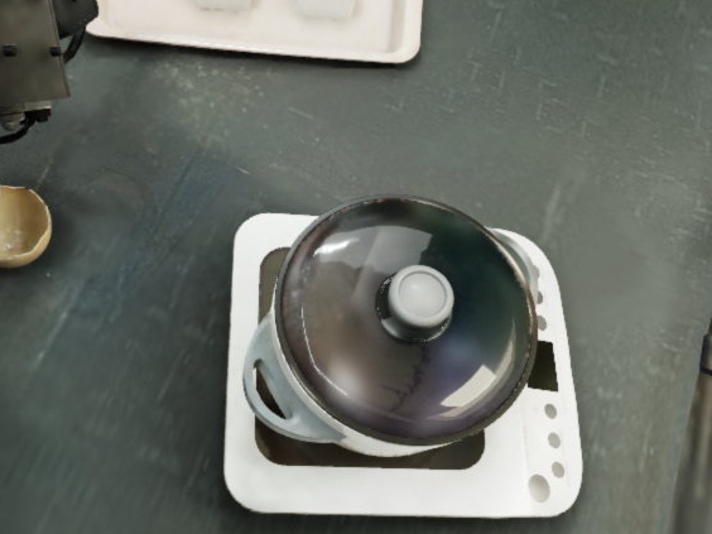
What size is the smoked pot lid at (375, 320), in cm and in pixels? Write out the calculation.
Physical span: about 11.5 cm
Edges: (275, 320), (537, 320)
Span in pixels = 537 - 275 = 262 px
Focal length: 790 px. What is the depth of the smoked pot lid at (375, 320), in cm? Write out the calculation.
Distance = focal length * physical span / span in pixels = 790 * 11.5 / 262 = 34.7 cm
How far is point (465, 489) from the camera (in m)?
0.37
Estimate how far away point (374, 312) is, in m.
0.33
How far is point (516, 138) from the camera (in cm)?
50.4
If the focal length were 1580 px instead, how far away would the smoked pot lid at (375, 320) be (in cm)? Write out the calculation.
Distance = focal length * physical span / span in pixels = 1580 * 11.5 / 262 = 69.4 cm
